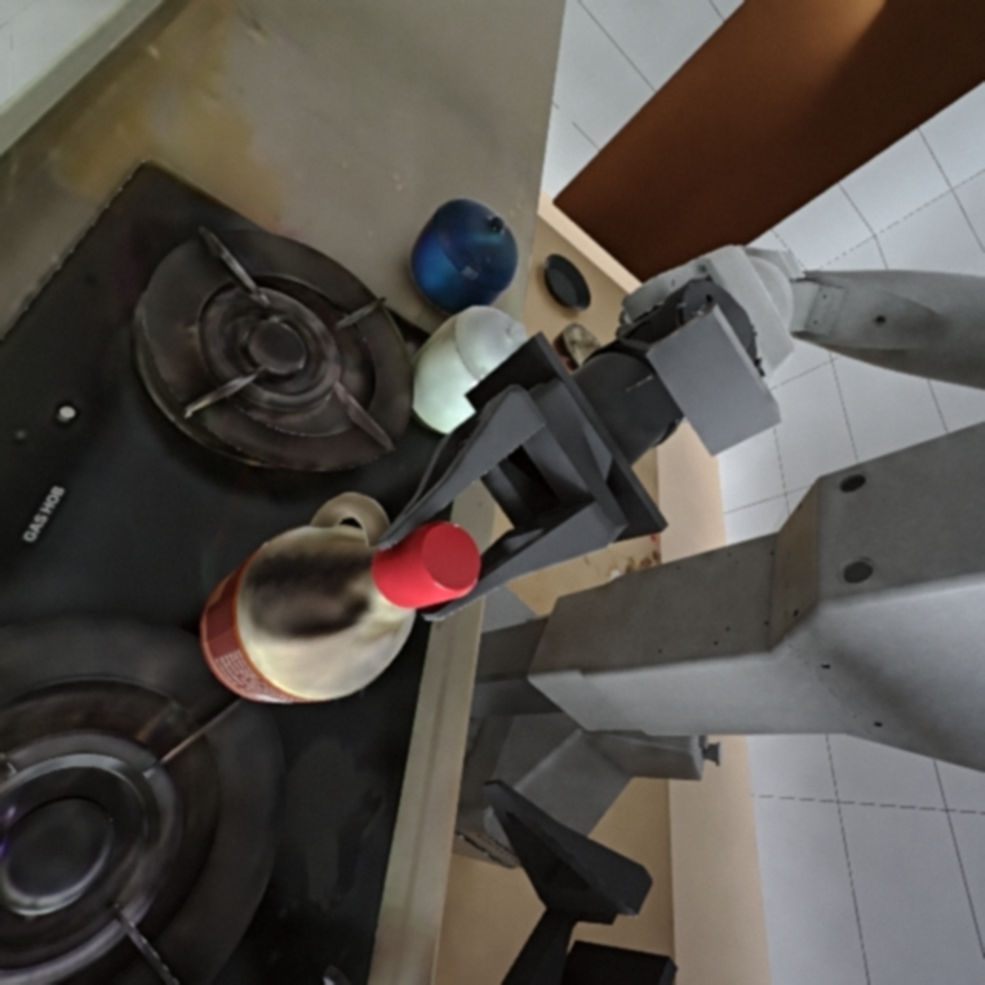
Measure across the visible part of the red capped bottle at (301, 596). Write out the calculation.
Actual size ≈ 8.7 cm
Endpoints: (266, 542), (361, 687)
Size in pixels = √((361 − 266)² + (687 − 542)²) = 173 px
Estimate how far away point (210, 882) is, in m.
0.35
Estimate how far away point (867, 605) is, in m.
0.46
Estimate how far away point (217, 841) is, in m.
0.36
